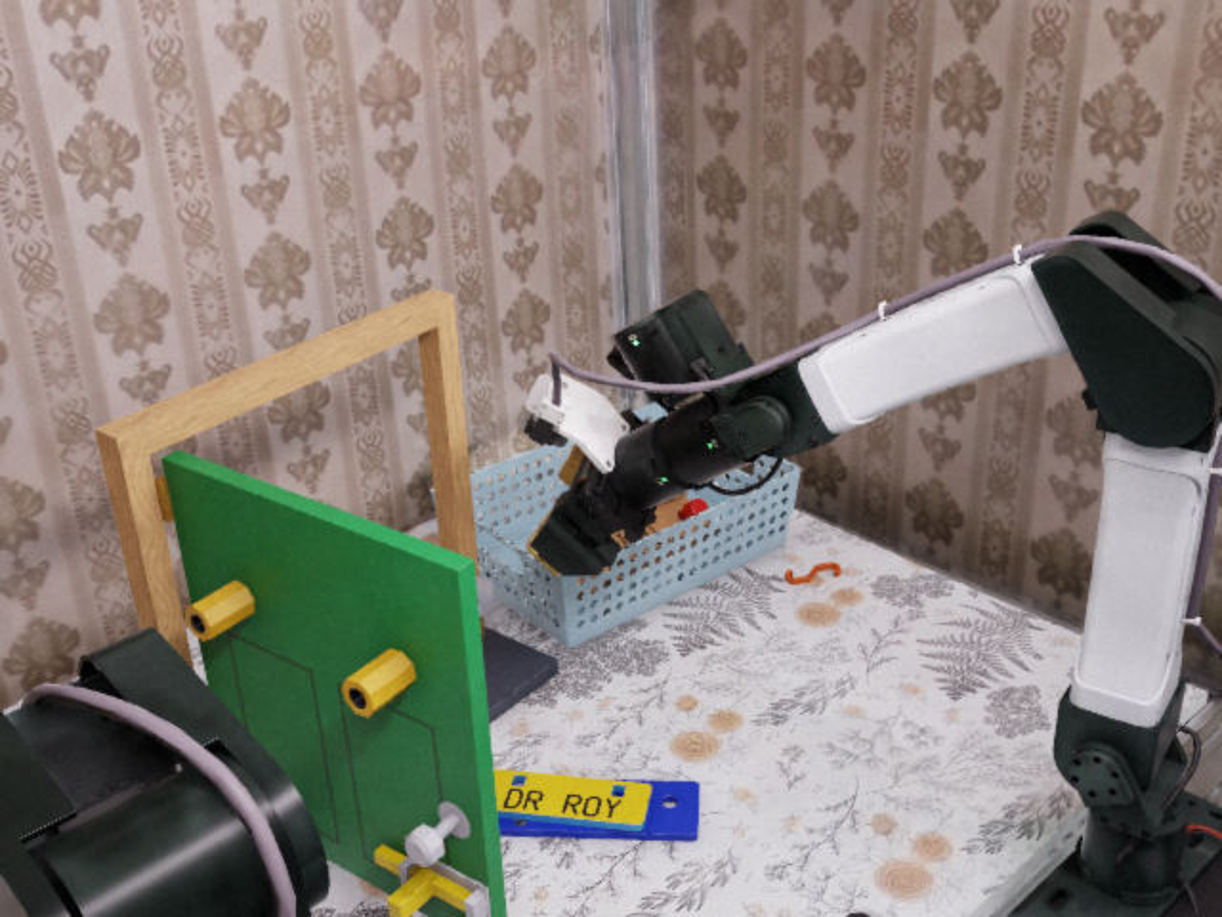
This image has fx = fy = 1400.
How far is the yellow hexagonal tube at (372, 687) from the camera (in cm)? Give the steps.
True span: about 4.2 cm
Edges: (349, 704), (408, 661)
Span in the image = sqrt((408 - 349)^2 + (704 - 661)^2) = 73 px
Depth = focal length * true span / span in the image = 1400 * 4.2 / 73 = 80.5 cm
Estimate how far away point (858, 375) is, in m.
0.884
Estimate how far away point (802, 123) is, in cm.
133.9
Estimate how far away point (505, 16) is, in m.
1.352
